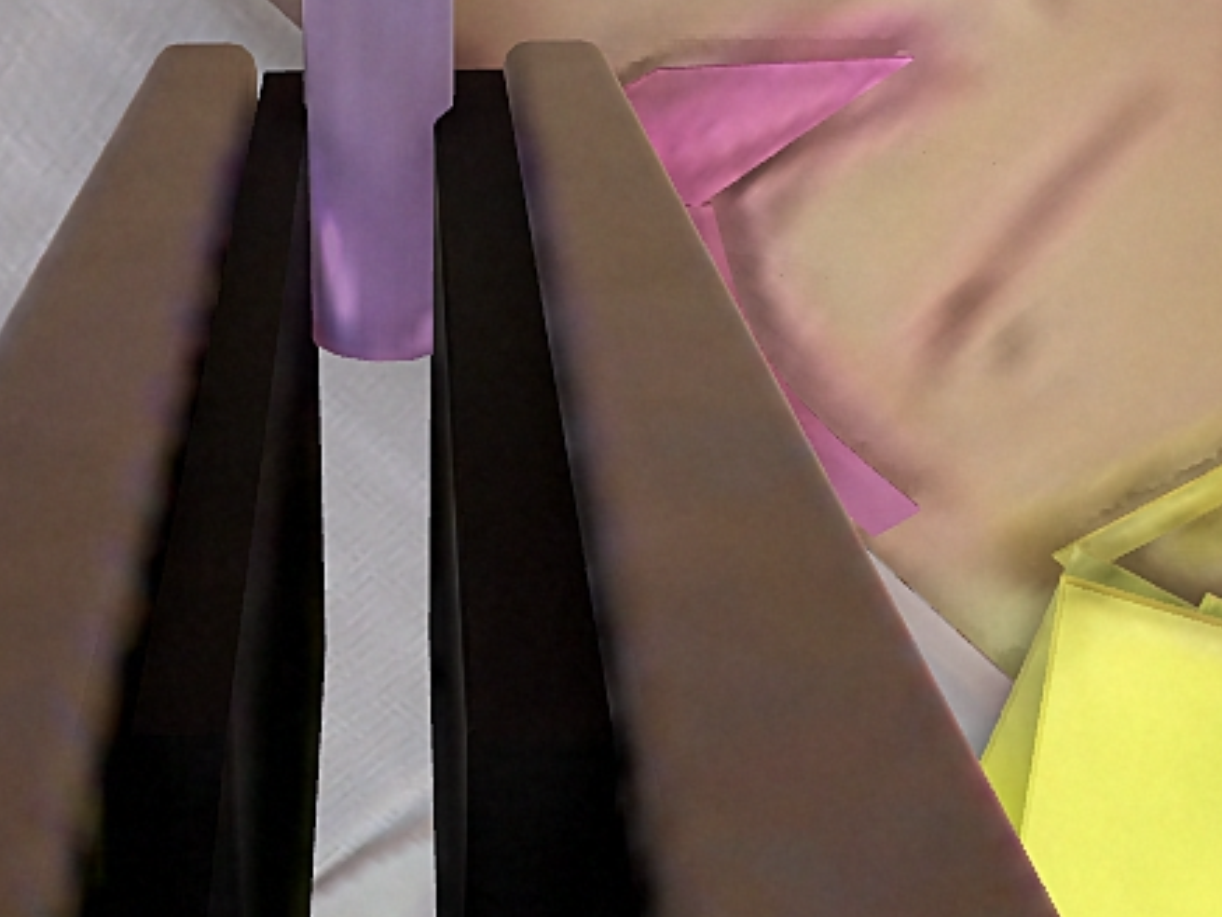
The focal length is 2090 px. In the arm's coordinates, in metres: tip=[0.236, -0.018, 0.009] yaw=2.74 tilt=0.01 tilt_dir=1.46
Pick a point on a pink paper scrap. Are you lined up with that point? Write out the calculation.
Pink paper scrap: pixel (725, 110)
Spot straight below the gripper: (384, 57)
Error right in the image: about 0.023 m
Error up in the image: about -0.003 m
Image right, in the arm's axes = (cos(yaw), sin(yaw)) = (cos(2.74), sin(2.74)) = (-0.920, 0.391)
Image up, in the arm's axes = (-sin(yaw), cos(yaw)) = (-0.391, -0.920)
Move = error right * image right + error up * image up = 0.023 * (-0.920, 0.391) + (-0.003) * (-0.391, -0.920) = (-0.020, 0.012) m
New position = tip + move = (0.236, -0.018) + (-0.020, 0.012) = (0.216, -0.006) m
Distance to move = sqrt((-0.020)^2 + 0.012^2) = 0.023 m
Lined up (within 0.02 m)? 0.023 >= 0.02, so no
